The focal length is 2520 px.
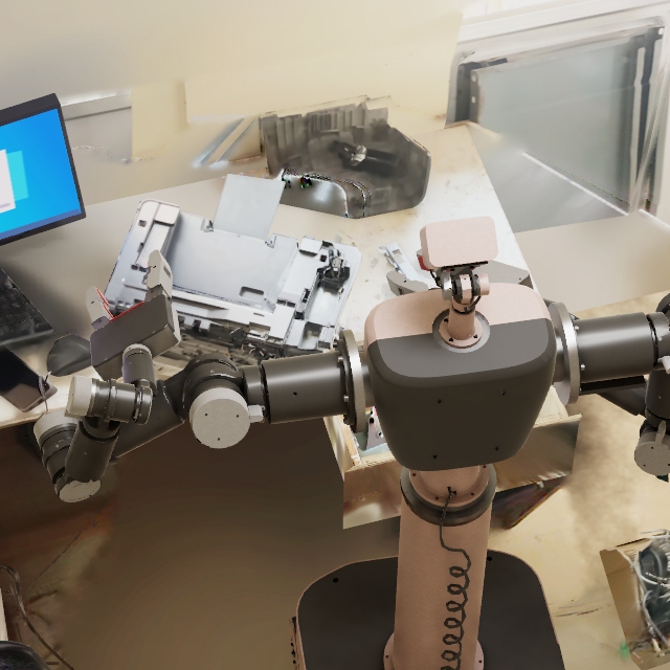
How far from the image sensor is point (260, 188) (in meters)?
4.533

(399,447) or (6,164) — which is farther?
(6,164)

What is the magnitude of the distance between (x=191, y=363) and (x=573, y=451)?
867 mm

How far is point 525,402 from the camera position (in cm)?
400.2

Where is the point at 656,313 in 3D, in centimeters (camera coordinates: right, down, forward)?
(52.1, -3.5, 407.4)

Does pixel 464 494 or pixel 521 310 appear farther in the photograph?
pixel 464 494

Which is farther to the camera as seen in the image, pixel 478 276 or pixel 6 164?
pixel 6 164

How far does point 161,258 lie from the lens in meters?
4.213

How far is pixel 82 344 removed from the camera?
4.533 meters

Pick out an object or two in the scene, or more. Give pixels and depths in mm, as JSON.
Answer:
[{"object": "dark printer panel", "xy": [342, 170], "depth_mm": 4824}, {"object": "dark grey mouse", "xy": [66, 349], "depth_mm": 4527}]

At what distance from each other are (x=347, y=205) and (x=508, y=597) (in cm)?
82.6

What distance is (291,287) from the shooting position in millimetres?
4413

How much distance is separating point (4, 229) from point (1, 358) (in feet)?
0.789

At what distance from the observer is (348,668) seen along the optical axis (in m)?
4.792

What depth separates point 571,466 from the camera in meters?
4.610

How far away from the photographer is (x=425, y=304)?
4002 mm

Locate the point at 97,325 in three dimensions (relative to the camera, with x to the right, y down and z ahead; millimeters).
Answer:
(-390, -16, 4137)

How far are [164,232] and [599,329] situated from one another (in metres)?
0.874
